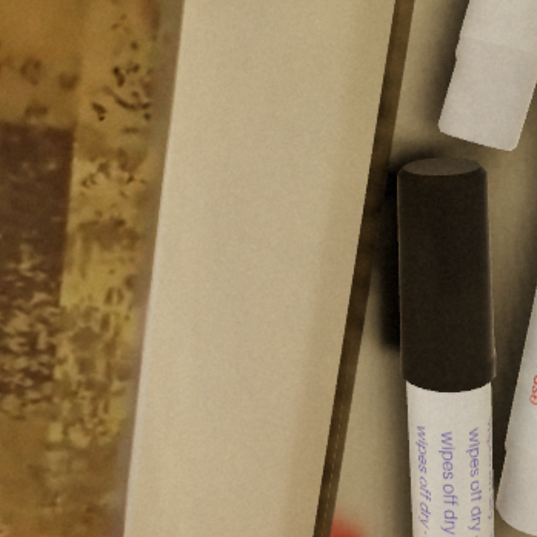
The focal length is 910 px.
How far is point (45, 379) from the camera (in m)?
1.011
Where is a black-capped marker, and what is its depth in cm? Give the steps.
Pixel: (453, 474)
Opposite edges: (411, 466), (492, 465)
Span in the image = √((492 - 411)² + (466 - 465)²) = 81 px
True span ≈ 1.5 cm
Distance = focal length × true span / span in the image = 910 × 1.5 / 81 = 16.9 cm
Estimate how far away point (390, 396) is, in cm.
18.0
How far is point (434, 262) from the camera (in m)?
0.158
